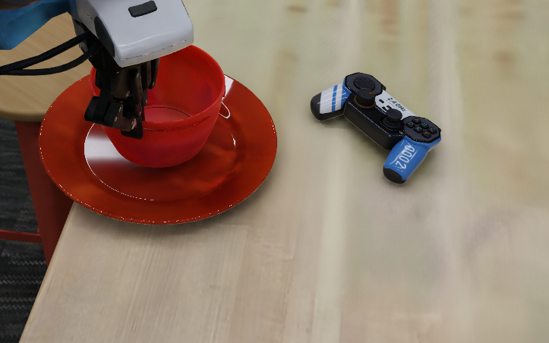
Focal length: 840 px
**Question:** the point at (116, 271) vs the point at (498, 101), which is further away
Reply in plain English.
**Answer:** It would be the point at (498, 101).

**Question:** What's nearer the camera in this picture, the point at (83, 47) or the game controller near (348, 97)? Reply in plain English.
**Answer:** The point at (83, 47) is the nearer one.

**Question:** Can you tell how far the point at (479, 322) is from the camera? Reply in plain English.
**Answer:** 81.8 centimeters or so.

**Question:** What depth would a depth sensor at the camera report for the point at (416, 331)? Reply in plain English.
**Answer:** 80.3 centimeters from the camera.

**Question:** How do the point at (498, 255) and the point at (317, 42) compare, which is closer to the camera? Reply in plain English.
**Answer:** The point at (498, 255), it seems.

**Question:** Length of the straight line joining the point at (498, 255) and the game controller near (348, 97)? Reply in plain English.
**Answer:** My estimate is 24.9 centimeters.

